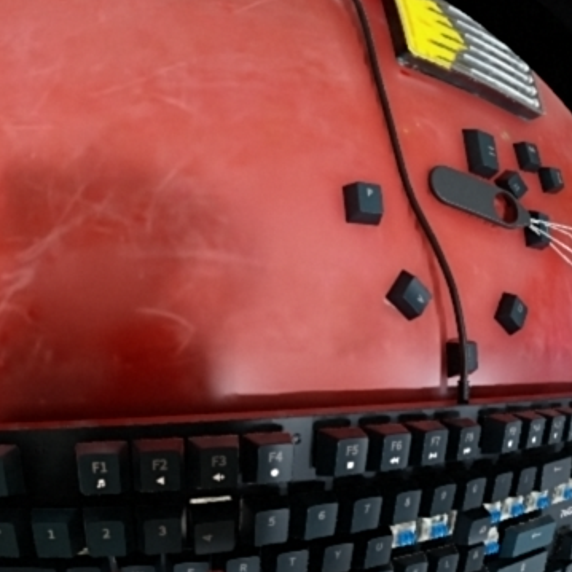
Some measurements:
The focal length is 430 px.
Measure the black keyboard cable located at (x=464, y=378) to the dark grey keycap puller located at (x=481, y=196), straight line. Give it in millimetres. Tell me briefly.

Close to 100 mm.

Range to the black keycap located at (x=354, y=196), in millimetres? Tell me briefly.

It's about 195 mm away.

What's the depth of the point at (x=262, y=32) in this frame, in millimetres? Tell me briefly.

Looks like 202 mm.

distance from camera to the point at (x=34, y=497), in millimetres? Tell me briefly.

The depth is 121 mm.

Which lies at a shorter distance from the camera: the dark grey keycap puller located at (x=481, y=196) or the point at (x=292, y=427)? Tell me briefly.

The point at (x=292, y=427) is closer to the camera.

